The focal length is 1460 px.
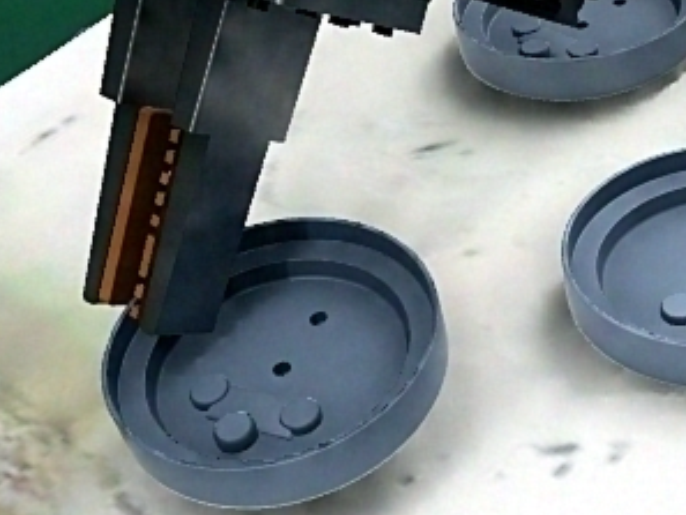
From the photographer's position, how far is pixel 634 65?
0.349 meters

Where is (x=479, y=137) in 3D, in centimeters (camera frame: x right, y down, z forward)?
(3.3, -2.9, 35.6)

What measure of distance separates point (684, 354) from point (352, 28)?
0.567 ft

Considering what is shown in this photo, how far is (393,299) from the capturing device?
0.280m

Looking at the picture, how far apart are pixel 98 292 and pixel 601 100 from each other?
5.52 inches

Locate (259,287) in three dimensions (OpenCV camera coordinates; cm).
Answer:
(-1.7, 0.6, 29.5)

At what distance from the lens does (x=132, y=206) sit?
0.915 feet

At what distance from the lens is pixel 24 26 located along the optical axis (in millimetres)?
2105

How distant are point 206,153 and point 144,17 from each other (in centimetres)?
2.8

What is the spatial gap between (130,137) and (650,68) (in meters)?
0.137

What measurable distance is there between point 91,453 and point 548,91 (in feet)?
0.462

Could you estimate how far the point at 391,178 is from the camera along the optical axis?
0.350 meters

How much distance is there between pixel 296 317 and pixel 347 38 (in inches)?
5.46

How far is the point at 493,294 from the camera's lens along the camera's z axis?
0.310 m

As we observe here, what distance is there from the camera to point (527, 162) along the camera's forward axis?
0.344 metres

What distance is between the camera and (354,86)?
385 millimetres

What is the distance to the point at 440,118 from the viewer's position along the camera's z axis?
365mm

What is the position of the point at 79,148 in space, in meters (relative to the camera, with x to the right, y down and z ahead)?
(-0.068, -0.028, 0.387)
